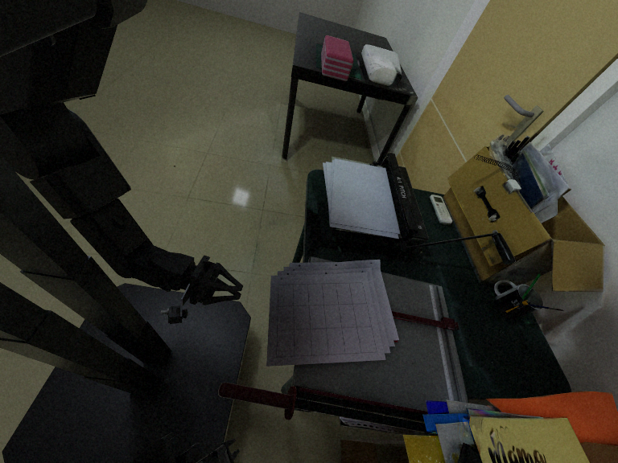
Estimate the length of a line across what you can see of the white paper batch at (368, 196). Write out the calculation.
Physical size ≈ 22.6 cm
Opposite edges: (332, 190), (392, 200)
Apparent size = √((392 − 332)² + (200 − 190)²) = 61 px
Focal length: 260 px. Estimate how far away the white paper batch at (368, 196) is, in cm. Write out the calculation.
Distance = focal length × physical size ÷ apparent size = 260 × 22.6 ÷ 61 = 96.3 cm
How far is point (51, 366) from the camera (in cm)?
105.2
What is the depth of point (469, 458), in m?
0.452
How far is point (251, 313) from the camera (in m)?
1.365
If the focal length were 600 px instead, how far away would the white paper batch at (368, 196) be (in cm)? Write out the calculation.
Distance = focal length × physical size ÷ apparent size = 600 × 22.6 ÷ 61 = 222.3 cm
